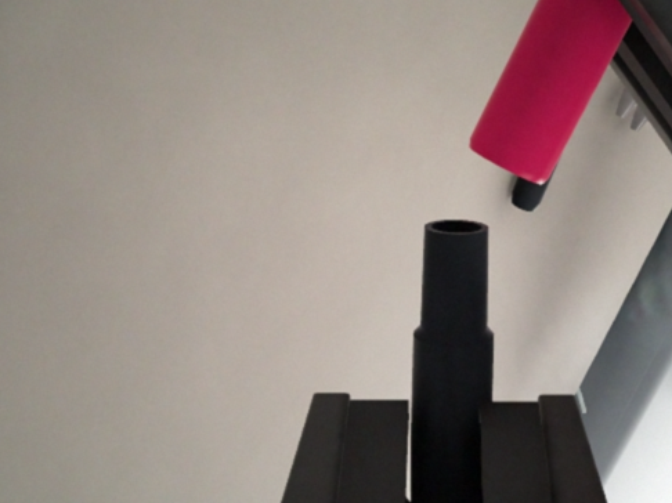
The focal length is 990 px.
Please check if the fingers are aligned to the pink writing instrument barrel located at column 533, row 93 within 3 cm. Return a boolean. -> False
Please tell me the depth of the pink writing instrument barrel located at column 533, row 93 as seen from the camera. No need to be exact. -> Around 11 cm
